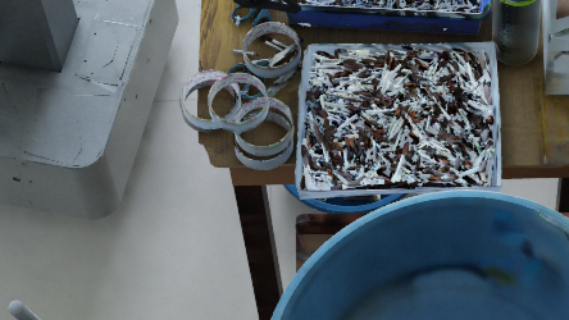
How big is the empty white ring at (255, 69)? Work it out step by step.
Physical size ≈ 9.0 cm
Edge pixels: (242, 49), (301, 49)
Apparent size = 301 − 242 = 59 px
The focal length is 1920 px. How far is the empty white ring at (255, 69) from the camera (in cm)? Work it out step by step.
Depth = focal length × physical size ÷ apparent size = 1920 × 9.0 ÷ 59 = 292.9 cm
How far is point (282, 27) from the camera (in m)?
2.806
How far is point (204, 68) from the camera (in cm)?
280.0
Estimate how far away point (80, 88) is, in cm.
344.1
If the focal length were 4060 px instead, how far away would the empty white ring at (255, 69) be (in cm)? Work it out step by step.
Depth = focal length × physical size ÷ apparent size = 4060 × 9.0 ÷ 59 = 619.3 cm
